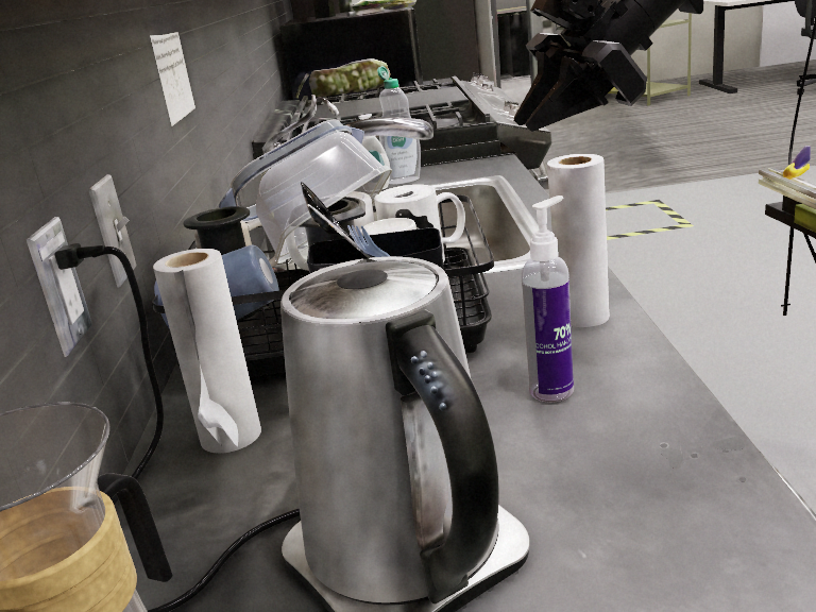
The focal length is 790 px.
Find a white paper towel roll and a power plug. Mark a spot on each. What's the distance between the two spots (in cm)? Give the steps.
White paper towel roll: at (183, 295), depth ≈ 74.6 cm
Power plug: at (72, 259), depth ≈ 69.7 cm
Offset in the image plane ≈ 9.0 cm
Depth offset = 74.6 − 69.7 = 4.9 cm
Total distance = √(offset in the image plane² + depth offset²) = √(9.0² + 4.9²) = 10.2 cm
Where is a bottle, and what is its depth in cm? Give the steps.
Position in the image: (555, 362)
Edge pixels: (524, 331), (570, 329)
Size in pixels = √((570 − 524)² + (331 − 329)²) = 46 px
True size ≈ 4.6 cm
Distance from the camera = focal length × true size / size in pixels = 790 × 4.6 / 46 = 79.0 cm
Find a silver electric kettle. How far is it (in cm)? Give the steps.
Position in the image: (381, 442)
Edge pixels: (372, 258), (411, 603)
Size in pixels = √((411 − 372)² + (603 − 258)²) = 347 px
True size ≈ 24.9 cm
Distance from the camera = focal length × true size / size in pixels = 790 × 24.9 / 347 = 56.7 cm
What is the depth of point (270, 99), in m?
2.277
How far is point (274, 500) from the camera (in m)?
0.732
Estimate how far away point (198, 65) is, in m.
1.405
